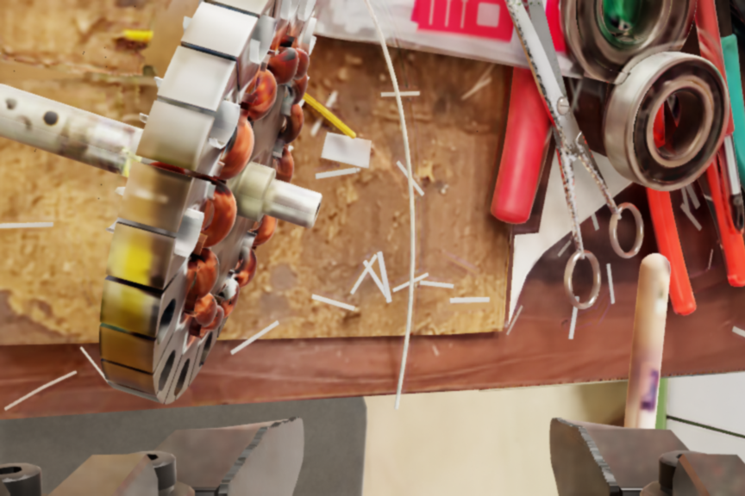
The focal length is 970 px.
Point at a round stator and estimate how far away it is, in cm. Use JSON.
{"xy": [247, 118], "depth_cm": 24.5}
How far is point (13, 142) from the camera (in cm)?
31.0
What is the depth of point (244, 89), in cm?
24.5
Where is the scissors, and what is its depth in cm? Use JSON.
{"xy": [541, 65], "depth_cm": 39.9}
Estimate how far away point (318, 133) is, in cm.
37.0
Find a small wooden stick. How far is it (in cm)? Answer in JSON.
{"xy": [655, 283], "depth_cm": 18.9}
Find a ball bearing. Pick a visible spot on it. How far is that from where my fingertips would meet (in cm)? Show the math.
Where the fingertips would meet: at (426, 436), depth ≈ 16.9 cm
Ball bearing: at (634, 110), depth ≈ 41.9 cm
Forward = object depth − fingertip depth = 41.9 − 16.9 = 25.0 cm
Right of the fingertips ≈ 8.6 cm
Down from the fingertips ≈ -9.2 cm
Total distance = √(forward² + right² + down²) = √(25.0² + 8.6² + (-9.2)²) = 28.0 cm
